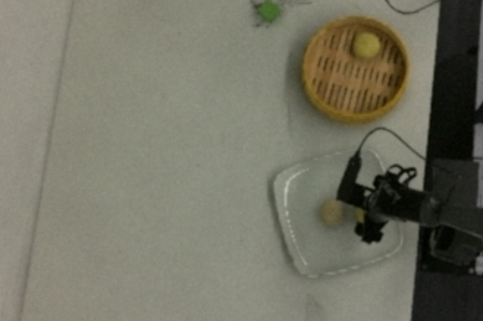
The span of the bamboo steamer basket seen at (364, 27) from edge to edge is 0.22m.
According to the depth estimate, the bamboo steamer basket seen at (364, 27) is 1.87m from the camera.
